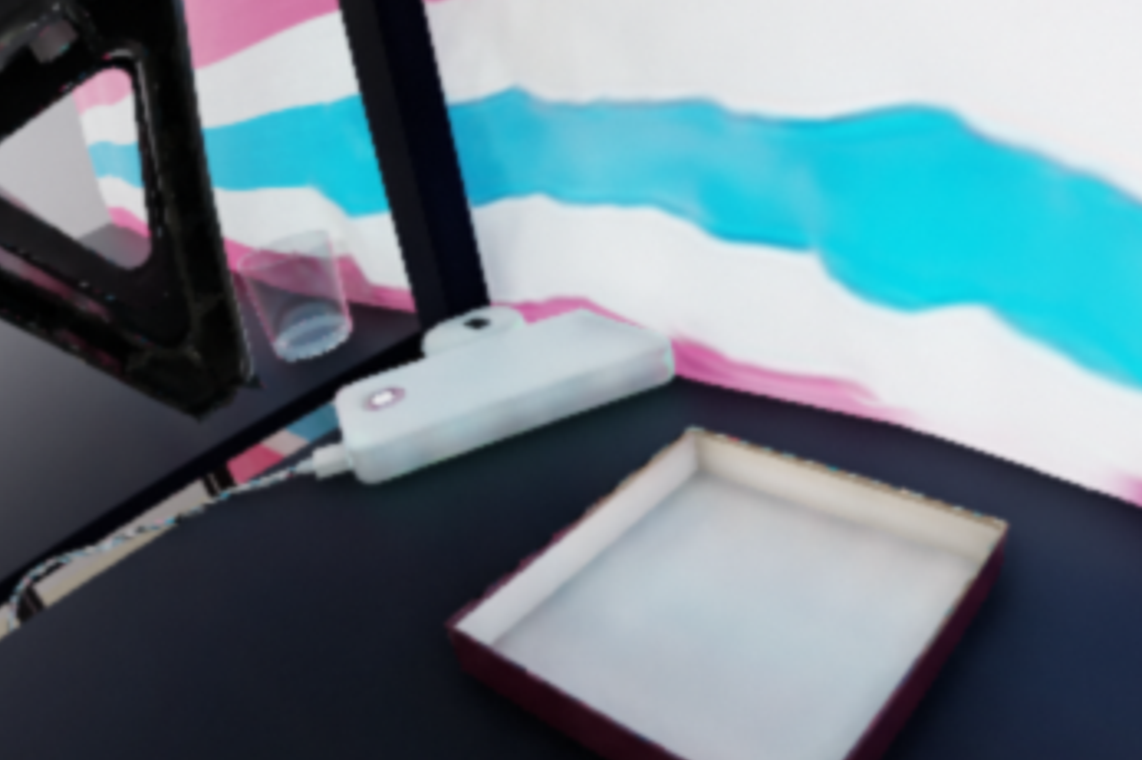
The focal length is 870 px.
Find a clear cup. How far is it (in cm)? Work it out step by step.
Pixel: (311, 301)
Edges: (256, 310), (342, 281)
Size in the image = sqrt((342 - 256)**2 + (310 - 281)**2) = 91 px
Actual size ~ 5.6 cm
Distance from the camera = focal length * actual size / size in the image = 870 * 5.6 / 91 = 53.5 cm
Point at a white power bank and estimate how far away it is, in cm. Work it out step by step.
Pixel: (452, 389)
Edges: (342, 440), (660, 334)
Size in the image = sqrt((660 - 342)**2 + (440 - 334)**2) = 335 px
Actual size ~ 14.9 cm
Distance from the camera = focal length * actual size / size in the image = 870 * 14.9 / 335 = 38.7 cm
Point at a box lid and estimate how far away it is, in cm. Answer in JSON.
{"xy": [682, 653], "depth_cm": 25.0}
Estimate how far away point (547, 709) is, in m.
0.234
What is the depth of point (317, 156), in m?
0.539
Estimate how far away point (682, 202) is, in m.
0.334
